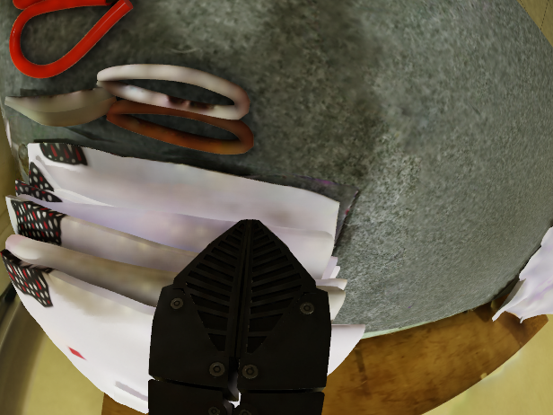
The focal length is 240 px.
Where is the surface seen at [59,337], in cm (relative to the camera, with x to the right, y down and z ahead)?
(-16.9, 10.2, 11.2)

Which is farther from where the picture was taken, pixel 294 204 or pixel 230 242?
pixel 294 204

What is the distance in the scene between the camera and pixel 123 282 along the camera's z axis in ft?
0.335

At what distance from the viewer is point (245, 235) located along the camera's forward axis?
0.102 meters

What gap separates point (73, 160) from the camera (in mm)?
127

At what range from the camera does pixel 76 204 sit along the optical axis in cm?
11.9

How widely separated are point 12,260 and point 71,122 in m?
0.098

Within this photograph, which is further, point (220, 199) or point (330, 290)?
point (220, 199)

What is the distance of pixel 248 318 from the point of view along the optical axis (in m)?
0.070

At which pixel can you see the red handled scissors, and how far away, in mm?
[123,7], 78 mm

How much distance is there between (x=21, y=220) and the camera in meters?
0.100

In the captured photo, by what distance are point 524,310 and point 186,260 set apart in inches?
31.47

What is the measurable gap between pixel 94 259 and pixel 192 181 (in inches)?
3.09

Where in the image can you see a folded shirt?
[110, 348]

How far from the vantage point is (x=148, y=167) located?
0.454 ft

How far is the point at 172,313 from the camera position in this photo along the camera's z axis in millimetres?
69

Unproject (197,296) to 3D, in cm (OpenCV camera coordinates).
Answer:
(-2.7, 3.1, 7.6)

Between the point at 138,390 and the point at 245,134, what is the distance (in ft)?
0.767
